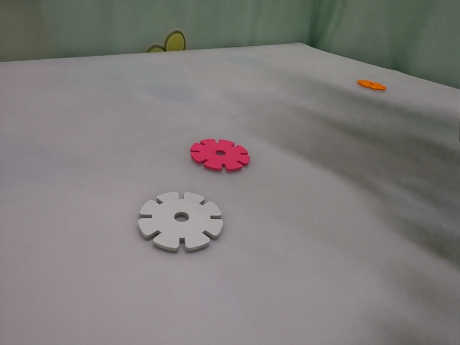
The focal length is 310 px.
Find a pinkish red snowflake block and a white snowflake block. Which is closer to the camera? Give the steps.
Pinkish red snowflake block: pixel (215, 161), depth ≈ 15.8 cm
White snowflake block: pixel (165, 214), depth ≈ 11.9 cm
Comparison: 11.9 < 15.8
Answer: white snowflake block
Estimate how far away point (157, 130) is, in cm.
18.4
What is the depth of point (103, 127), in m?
0.177
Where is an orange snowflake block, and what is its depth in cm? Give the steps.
Location: (365, 84)
Edge pixels: (357, 81), (385, 89)
Span in the image = √((385 - 357)² + (89 - 81)²) = 29 px
True span ≈ 3.2 cm
Distance = focal length · true span / span in the image = 310 · 3.2 / 29 = 34.2 cm
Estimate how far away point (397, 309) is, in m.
0.101
